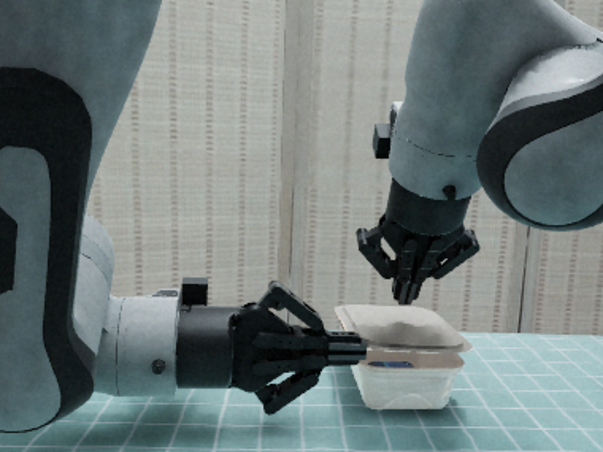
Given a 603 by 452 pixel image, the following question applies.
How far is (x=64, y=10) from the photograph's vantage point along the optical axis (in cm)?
32.2

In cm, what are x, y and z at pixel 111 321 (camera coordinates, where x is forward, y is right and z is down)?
(53.1, -15.8, 8.0)

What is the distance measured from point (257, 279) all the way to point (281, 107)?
1.125 feet

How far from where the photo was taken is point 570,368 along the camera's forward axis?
0.770 metres

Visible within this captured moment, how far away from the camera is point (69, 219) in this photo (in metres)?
0.353

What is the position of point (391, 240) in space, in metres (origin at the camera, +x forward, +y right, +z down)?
(0.614, 0.088, 0.014)

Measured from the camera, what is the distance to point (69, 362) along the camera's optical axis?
0.406 meters

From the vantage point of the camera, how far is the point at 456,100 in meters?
0.478

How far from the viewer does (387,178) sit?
49.95 inches

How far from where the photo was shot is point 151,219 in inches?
45.19

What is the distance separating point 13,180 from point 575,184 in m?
0.324

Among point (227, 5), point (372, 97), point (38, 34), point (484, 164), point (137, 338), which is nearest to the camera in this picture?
point (38, 34)

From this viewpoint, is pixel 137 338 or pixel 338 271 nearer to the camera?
pixel 137 338

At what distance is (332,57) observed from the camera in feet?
4.066

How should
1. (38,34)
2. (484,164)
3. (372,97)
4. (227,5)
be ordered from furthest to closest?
(372,97)
(227,5)
(484,164)
(38,34)

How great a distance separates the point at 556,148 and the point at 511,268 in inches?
37.98

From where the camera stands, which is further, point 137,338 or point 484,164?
point 137,338

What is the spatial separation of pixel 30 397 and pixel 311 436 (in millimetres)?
263

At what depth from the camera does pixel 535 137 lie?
0.388 meters

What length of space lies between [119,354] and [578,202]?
0.370m

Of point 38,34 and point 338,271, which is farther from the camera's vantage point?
point 338,271

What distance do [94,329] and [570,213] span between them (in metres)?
0.333

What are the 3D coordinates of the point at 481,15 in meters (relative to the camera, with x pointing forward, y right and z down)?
(0.439, 0.125, -0.146)
